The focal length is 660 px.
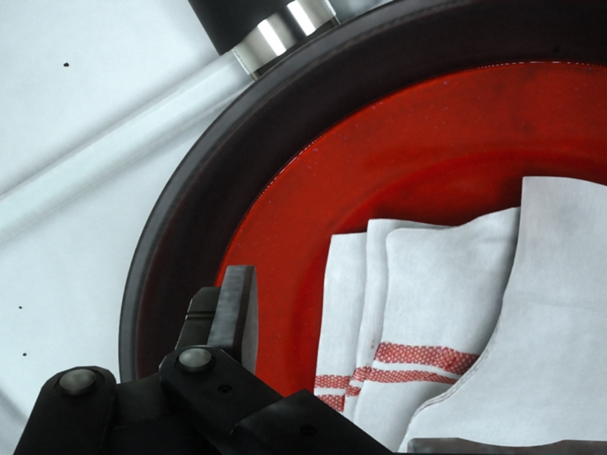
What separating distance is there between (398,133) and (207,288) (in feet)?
0.428

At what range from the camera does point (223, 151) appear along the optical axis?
0.807 ft

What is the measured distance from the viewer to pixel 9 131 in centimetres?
28.6

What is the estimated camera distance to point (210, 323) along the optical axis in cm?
13.5

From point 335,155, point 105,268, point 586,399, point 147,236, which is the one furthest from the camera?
point 105,268

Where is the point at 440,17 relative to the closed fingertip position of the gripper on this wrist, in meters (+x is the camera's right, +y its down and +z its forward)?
(0.017, -0.086, 0.062)

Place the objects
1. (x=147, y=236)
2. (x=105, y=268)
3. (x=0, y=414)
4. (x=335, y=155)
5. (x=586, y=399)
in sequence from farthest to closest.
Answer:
1. (x=0, y=414)
2. (x=105, y=268)
3. (x=586, y=399)
4. (x=335, y=155)
5. (x=147, y=236)

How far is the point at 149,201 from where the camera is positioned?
29.4cm

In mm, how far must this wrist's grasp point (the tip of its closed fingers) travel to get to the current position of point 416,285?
93

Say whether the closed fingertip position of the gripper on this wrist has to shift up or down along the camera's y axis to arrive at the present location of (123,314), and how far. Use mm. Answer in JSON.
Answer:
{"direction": "down", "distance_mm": 20}

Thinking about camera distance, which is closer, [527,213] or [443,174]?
[527,213]

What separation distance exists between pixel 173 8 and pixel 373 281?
0.138m

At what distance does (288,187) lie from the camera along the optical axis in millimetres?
261

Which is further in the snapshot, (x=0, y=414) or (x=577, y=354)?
(x=0, y=414)

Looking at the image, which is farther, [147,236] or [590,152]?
[590,152]

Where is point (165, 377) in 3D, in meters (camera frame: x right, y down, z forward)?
(-0.023, 0.025, 0.109)

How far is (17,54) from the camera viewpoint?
273 millimetres

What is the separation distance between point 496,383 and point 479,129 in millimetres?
99

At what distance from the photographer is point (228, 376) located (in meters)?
0.109

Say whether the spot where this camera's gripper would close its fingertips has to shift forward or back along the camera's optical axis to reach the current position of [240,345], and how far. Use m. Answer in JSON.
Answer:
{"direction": "back", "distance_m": 0.050}

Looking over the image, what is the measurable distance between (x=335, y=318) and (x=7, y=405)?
0.600 feet

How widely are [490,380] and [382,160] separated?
0.095 metres

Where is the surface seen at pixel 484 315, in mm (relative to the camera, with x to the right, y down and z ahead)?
(72, 35, 267)

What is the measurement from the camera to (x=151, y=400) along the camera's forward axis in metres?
0.111

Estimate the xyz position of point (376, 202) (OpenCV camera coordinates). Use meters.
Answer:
(0.031, -0.011, 0.278)

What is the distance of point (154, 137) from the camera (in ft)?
0.840

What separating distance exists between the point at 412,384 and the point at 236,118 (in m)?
0.144
